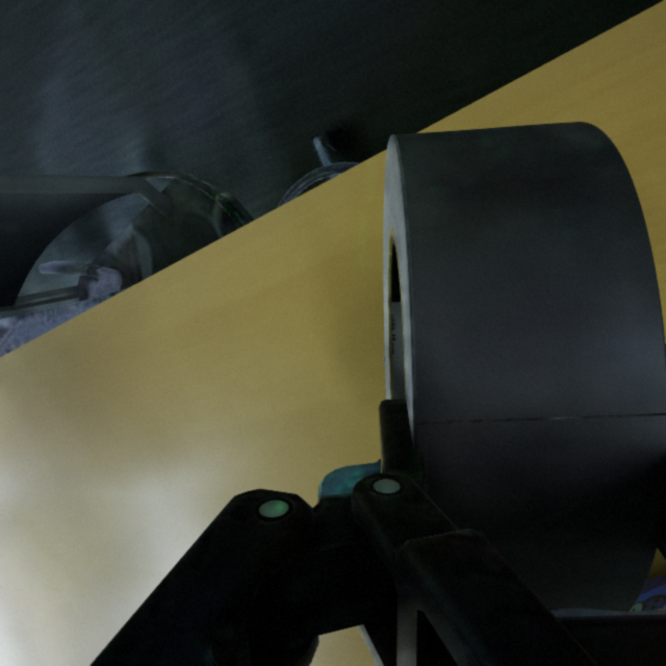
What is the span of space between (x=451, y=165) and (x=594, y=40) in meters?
0.288

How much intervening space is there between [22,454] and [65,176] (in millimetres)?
365

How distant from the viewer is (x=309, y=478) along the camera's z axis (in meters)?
0.647

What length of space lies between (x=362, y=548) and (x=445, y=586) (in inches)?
1.12

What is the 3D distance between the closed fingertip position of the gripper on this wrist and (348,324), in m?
0.397

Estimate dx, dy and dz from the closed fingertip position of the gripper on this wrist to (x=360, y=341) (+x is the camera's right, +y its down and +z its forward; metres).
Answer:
(-0.019, -0.015, 0.392)

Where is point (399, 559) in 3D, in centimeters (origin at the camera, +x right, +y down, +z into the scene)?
(0.9, 3.0, 10.1)

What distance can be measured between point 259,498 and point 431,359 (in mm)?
41

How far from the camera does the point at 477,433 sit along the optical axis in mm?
138

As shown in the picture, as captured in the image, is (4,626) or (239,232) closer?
(239,232)

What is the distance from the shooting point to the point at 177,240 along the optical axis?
1.081 meters

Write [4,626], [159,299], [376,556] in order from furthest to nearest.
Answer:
[4,626] → [159,299] → [376,556]

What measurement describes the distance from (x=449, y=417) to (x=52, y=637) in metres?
1.157

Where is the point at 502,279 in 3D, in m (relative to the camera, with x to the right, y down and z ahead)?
(0.032, -0.010, 0.141)

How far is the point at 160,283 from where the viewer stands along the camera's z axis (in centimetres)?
69.0

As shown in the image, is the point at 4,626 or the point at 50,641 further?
the point at 4,626

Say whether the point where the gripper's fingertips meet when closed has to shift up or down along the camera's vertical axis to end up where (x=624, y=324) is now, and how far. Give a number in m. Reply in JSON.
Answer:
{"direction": "up", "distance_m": 0.023}

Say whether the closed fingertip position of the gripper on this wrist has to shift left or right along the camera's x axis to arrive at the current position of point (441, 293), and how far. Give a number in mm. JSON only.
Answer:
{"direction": "left", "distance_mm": 20}

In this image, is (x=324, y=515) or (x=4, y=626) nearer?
(x=324, y=515)

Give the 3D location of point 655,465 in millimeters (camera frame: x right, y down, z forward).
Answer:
(59, 24, 138)

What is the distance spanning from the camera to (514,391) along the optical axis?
0.137 metres

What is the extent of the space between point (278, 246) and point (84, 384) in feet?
1.180

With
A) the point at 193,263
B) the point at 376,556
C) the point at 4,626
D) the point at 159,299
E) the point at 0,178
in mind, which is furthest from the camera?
the point at 4,626

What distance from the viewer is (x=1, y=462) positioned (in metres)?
1.035

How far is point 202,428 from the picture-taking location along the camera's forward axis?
72.1cm

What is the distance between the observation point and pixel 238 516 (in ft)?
0.380

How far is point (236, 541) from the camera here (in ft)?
0.361
